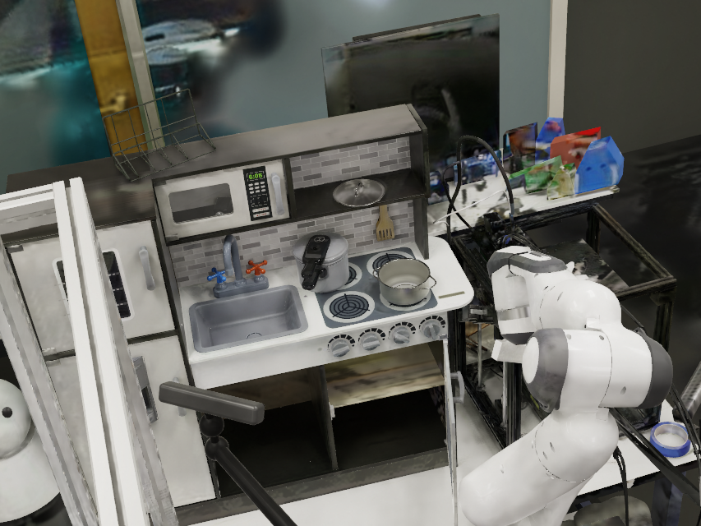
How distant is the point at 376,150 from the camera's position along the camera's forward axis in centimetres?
235.1

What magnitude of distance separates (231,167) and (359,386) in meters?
0.667

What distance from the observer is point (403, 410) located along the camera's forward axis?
2.661 m

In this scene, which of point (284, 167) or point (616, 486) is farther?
point (616, 486)

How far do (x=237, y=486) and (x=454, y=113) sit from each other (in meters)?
1.118

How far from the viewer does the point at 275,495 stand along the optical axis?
8.240 ft

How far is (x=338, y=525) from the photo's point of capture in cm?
246.5

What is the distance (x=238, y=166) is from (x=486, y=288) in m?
0.674

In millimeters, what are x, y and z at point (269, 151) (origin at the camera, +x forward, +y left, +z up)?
(2179, 173, 239)

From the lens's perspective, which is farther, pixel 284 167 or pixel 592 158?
pixel 592 158

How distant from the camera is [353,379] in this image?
8.245 ft

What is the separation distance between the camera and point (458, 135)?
9.023ft

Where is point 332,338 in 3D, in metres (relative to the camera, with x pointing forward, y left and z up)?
(2.278, 0.041, -0.169)

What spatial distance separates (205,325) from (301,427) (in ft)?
1.453

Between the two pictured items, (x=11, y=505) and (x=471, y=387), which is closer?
(x=11, y=505)

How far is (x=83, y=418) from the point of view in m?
2.241

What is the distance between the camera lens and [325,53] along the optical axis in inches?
98.81
